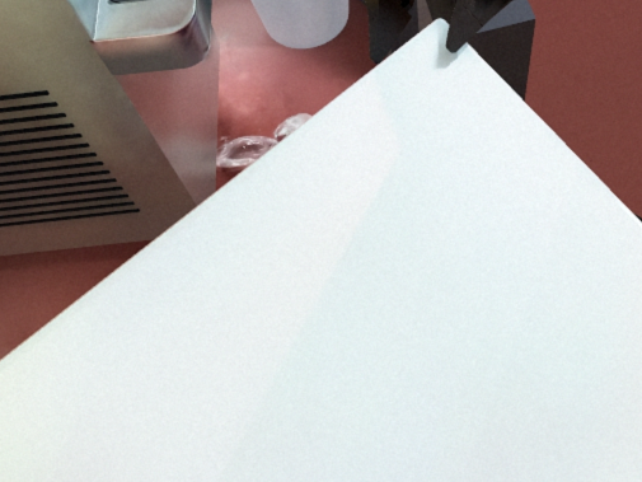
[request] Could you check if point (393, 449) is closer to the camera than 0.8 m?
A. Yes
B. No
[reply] A
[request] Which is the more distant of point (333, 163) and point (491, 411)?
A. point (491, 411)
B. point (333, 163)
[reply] B
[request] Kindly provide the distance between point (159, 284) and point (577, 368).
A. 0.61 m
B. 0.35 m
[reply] B
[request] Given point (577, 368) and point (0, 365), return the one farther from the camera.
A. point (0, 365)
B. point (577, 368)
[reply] A
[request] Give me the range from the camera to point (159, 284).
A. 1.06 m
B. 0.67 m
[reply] B
